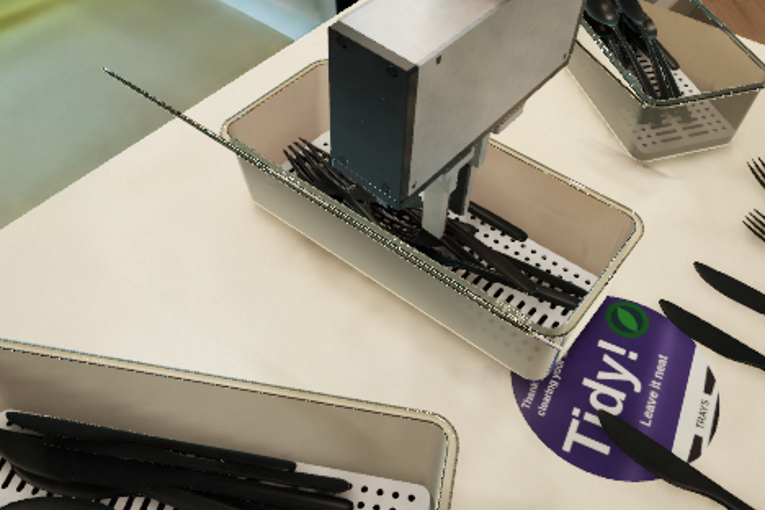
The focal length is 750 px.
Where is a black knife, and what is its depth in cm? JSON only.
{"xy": [146, 455], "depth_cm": 38.2}
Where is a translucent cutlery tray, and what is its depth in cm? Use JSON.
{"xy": [688, 126], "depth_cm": 55.3}
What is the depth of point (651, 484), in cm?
39.7
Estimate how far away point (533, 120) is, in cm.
60.6
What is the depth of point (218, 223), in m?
0.518
